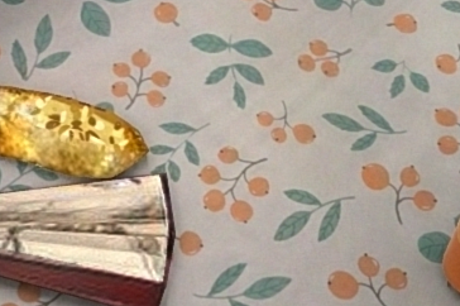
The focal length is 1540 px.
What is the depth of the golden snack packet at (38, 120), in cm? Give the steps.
Actual size: about 6.9 cm
Opposite edges: (27, 161), (46, 92)
Apparent size = sqrt((46 - 27)^2 + (161 - 92)^2) = 72 px
Depth = focal length * actual size / apparent size = 1540 * 6.9 / 72 = 147.6 cm
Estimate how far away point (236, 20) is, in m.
1.560
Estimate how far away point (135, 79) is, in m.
1.507
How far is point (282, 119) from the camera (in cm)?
149.6
